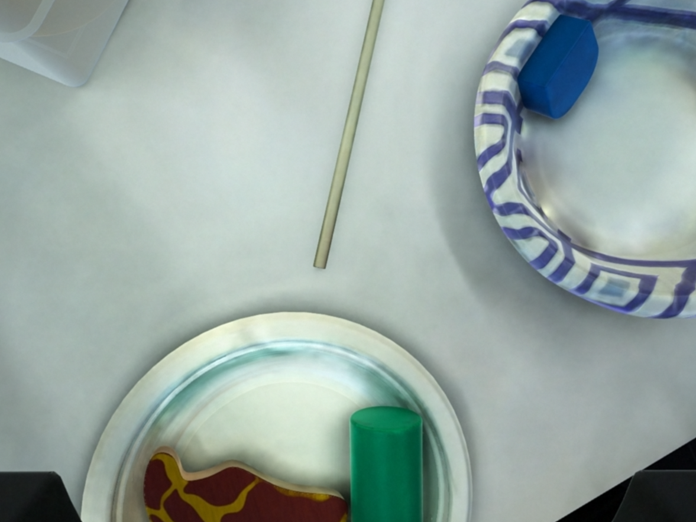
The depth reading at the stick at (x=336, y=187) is 21 cm.
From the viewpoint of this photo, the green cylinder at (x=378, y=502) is 19 cm away.
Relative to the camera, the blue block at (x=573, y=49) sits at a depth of 20 cm.
